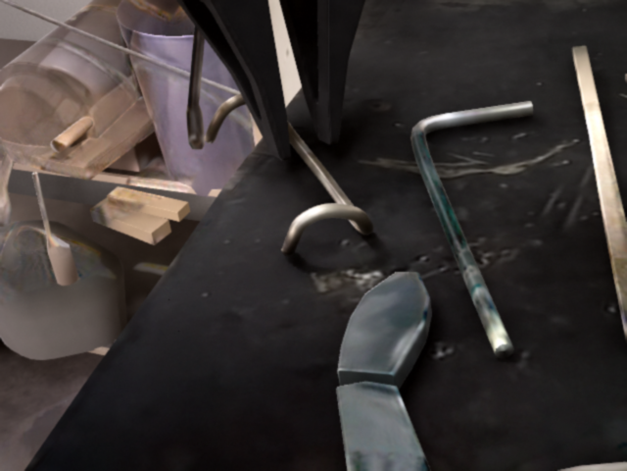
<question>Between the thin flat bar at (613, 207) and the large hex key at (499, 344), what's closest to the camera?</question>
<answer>large hex key</answer>
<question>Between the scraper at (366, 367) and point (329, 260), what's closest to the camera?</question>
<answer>scraper at (366, 367)</answer>
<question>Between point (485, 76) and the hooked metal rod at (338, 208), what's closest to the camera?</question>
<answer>hooked metal rod at (338, 208)</answer>
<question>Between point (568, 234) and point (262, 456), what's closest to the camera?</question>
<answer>point (262, 456)</answer>
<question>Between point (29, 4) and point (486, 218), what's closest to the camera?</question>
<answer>point (486, 218)</answer>
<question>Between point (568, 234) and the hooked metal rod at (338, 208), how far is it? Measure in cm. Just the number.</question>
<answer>7.5</answer>
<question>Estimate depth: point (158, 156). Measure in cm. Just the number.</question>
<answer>152.8</answer>
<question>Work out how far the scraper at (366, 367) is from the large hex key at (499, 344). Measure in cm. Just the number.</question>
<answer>3.7</answer>
